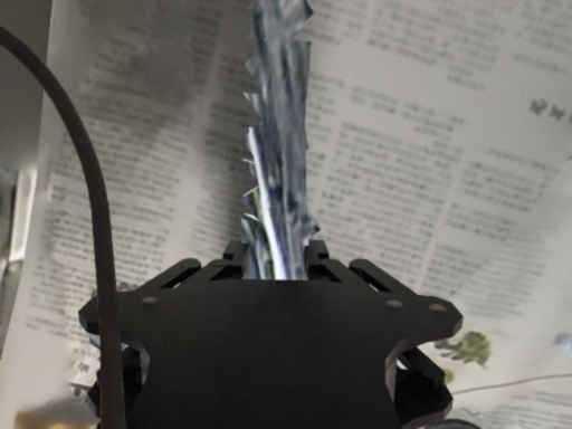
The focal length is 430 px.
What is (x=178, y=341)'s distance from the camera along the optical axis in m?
0.088

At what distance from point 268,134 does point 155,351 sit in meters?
0.090

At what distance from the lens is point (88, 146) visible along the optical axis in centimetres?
8.2

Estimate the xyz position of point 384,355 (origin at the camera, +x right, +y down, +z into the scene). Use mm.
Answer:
(19, 27, 84)

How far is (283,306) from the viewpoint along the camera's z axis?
0.341 feet

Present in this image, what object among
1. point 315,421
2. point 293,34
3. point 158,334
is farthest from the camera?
point 293,34

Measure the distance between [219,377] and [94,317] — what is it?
38 mm

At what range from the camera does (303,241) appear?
161 mm

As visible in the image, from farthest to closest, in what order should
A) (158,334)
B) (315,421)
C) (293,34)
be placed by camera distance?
(293,34)
(158,334)
(315,421)

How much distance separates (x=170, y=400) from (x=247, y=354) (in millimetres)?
18

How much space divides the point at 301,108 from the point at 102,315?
0.103 m

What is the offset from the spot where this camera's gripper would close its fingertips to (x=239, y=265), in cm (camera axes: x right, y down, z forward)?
(-1.2, -0.1, -3.3)

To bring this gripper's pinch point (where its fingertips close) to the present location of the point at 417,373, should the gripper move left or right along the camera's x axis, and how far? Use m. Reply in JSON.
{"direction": "right", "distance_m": 0.038}

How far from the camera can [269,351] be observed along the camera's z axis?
3.33 inches

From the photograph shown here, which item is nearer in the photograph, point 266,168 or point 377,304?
point 377,304

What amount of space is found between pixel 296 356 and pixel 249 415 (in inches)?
0.71

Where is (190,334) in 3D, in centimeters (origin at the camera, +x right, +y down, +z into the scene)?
(-2.0, 2.5, 9.1)

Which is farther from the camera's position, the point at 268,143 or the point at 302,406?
the point at 268,143

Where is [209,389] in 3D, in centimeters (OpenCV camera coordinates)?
(-1.3, 3.0, 7.3)

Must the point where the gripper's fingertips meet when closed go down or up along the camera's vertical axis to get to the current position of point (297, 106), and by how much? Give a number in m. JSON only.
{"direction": "up", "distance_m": 0.056}

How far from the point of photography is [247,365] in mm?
80

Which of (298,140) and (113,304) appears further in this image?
(298,140)

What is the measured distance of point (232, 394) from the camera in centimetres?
7.2

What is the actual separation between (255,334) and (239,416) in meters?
0.025

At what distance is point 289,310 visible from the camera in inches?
4.03

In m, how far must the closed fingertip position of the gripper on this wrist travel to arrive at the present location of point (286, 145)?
0.048

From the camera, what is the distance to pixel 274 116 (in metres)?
0.152
